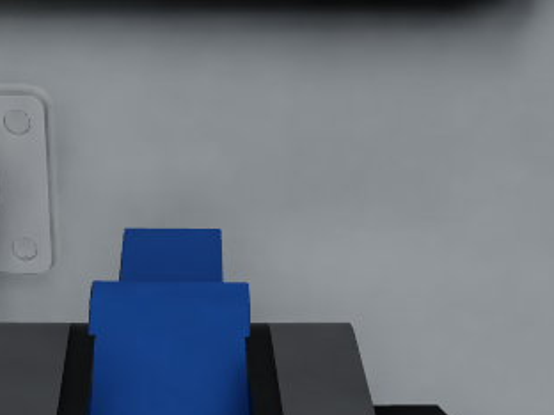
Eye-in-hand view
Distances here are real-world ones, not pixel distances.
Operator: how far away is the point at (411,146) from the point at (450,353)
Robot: 2.1 centimetres
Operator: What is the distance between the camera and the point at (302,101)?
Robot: 11.5 centimetres
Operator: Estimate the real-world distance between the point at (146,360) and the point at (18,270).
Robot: 4.7 centimetres
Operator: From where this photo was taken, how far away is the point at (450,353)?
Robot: 12.5 centimetres
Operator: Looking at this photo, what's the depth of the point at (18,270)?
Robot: 12.0 centimetres
